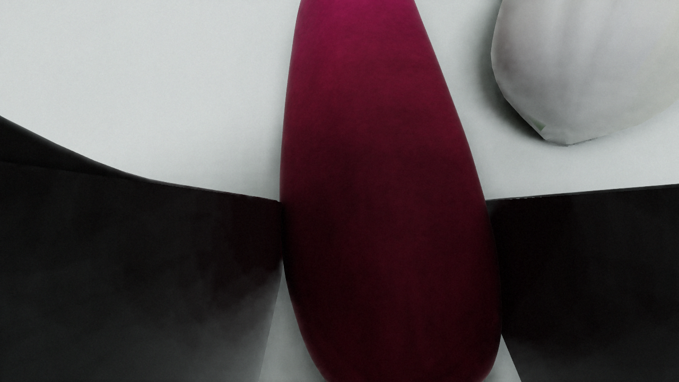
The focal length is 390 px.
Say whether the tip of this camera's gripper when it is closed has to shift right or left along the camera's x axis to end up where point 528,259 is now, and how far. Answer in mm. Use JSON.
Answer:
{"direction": "right", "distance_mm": 25}

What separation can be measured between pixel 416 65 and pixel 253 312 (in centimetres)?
6.0

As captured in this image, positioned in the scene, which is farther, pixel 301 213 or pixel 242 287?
pixel 301 213

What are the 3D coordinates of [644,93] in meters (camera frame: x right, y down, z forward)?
(0.064, -0.020, 0.083)

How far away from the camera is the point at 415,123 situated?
0.080 meters

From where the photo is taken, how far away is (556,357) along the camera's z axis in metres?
0.061

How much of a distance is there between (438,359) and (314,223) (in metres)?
0.034

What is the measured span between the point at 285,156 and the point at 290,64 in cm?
2.5

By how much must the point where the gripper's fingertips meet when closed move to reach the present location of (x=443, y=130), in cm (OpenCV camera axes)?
(1.3, -1.9, -1.6)

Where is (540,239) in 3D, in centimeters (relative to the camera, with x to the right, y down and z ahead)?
(3.3, 0.8, 6.4)

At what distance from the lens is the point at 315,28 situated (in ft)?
0.301

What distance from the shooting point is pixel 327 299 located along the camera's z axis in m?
0.076

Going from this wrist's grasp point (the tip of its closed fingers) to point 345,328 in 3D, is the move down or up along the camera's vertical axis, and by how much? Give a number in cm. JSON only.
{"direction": "down", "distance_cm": 1.9}

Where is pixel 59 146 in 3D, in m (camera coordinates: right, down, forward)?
(-0.017, -0.003, 0.024)

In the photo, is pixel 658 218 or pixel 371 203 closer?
pixel 658 218

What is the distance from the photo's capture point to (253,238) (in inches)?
2.55

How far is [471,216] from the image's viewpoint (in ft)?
0.250

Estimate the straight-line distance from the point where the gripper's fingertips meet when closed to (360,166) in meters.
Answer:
0.023

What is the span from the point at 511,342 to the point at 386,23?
7.1cm

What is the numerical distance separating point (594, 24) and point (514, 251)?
48 millimetres

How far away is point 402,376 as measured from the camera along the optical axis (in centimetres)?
6.6

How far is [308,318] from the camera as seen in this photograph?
0.080 meters

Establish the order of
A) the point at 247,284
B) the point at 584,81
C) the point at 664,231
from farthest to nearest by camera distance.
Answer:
the point at 584,81 > the point at 247,284 > the point at 664,231

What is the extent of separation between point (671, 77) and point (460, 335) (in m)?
0.068

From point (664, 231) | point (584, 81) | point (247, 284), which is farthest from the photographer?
point (584, 81)

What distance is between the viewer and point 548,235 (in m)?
0.062

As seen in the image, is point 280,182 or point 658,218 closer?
point 658,218
